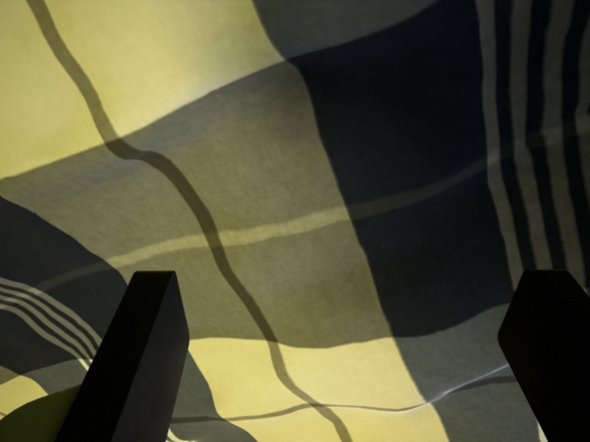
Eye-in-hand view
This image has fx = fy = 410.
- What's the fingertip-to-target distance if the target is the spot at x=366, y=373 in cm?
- 16 centimeters
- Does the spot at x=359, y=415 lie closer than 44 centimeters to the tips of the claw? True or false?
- True
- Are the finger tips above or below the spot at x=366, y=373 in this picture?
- Above
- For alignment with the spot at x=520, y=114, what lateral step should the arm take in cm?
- 8 centimeters to the right
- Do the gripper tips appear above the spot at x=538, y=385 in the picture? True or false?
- True
